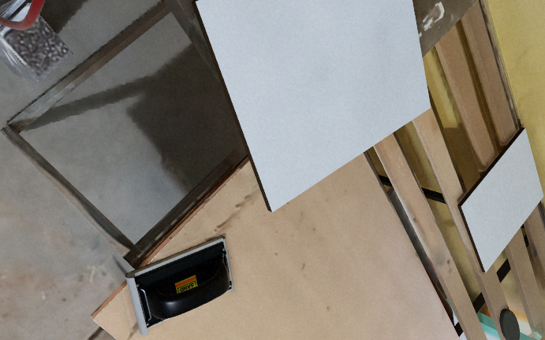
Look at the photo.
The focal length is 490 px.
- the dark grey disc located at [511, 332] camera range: 1503mm
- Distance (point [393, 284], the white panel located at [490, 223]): 356mm
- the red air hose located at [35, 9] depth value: 512mm
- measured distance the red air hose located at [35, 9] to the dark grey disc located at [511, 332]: 1539mm
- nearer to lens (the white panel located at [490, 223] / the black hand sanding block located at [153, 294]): The black hand sanding block
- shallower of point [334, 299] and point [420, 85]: Point [420, 85]
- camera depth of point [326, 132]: 611mm
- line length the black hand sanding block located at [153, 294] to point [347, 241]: 440mm
